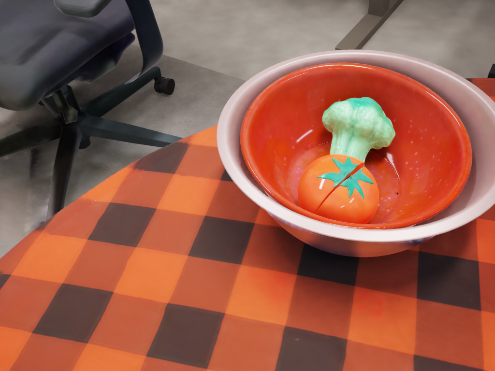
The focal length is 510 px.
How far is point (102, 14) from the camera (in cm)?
121.4
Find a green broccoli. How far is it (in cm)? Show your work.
Location: (363, 133)
Endpoints: (332, 136), (391, 122)
Size in the image = √((391 - 332)² + (136 - 122)²) = 61 px
True size ≈ 4.7 cm
Distance from the camera = focal length · true size / size in the image = 510 · 4.7 / 61 = 39.3 cm
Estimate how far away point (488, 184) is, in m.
0.314
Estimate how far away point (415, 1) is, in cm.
216.6
